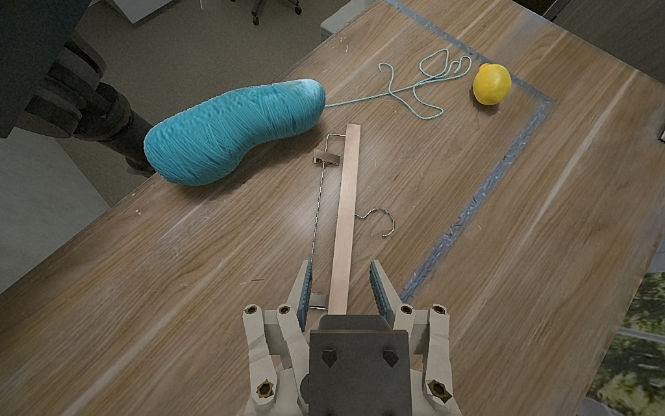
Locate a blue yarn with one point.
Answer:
(185, 140)

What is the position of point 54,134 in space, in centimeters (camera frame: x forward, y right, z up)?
(35.2, -48.9, 12.8)

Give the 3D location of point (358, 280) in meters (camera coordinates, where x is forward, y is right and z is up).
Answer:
(0.324, 0.043, -0.117)

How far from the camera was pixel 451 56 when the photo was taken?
0.451m

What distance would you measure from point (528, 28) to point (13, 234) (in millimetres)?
1700

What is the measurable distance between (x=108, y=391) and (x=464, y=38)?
0.922m

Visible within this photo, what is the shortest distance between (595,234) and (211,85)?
79.66 inches

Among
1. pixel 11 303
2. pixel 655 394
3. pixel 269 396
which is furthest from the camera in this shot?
pixel 11 303

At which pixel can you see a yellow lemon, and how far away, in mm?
[495,90], 372 mm

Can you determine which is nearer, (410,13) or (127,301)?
(127,301)

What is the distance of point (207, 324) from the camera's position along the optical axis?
305mm

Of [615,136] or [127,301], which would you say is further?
[615,136]

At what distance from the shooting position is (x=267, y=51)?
158.8 cm

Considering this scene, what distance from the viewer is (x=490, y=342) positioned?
30.2 cm

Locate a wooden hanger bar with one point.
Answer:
(339, 278)

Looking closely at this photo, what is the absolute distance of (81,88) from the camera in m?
0.340

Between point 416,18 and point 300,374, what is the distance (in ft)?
2.277

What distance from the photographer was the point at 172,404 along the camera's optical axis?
27.8 cm

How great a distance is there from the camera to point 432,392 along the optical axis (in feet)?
0.243

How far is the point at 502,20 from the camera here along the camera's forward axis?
484 mm
